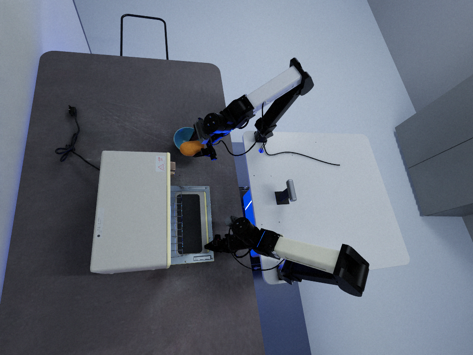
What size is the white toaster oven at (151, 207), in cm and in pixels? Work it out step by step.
Actual span ≈ 36.1 cm
Opposite edges: (151, 152), (151, 269)
Span in pixels = 269 - 152 = 117 px
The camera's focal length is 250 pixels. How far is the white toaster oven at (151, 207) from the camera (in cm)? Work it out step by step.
Depth = focal length · actual span / span in pixels = 250 · 36.1 / 117 = 77.1 cm
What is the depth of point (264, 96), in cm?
81.1
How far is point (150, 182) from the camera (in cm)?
78.6
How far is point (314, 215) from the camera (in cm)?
112.2
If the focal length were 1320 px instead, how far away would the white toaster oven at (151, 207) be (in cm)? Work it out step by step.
Depth = focal length · actual span / span in pixels = 1320 · 36.1 / 117 = 407.3 cm
